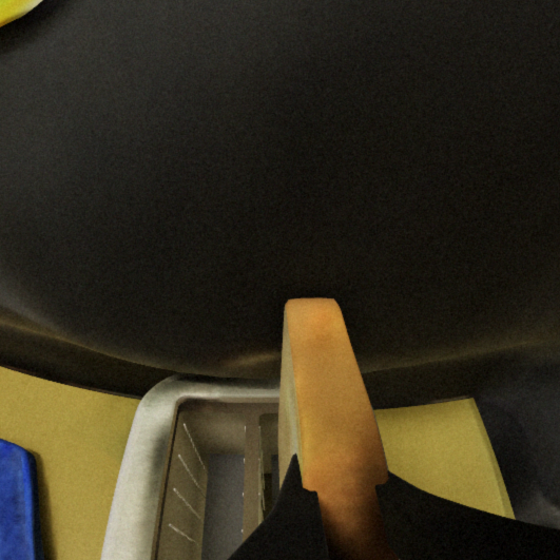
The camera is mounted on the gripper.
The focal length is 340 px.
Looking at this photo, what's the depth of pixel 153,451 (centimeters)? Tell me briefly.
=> Maybe 14.2 cm.
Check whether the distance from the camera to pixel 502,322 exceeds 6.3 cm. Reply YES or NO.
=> YES
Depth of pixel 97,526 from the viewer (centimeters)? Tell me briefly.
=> Roughly 21.9 cm from the viewpoint.
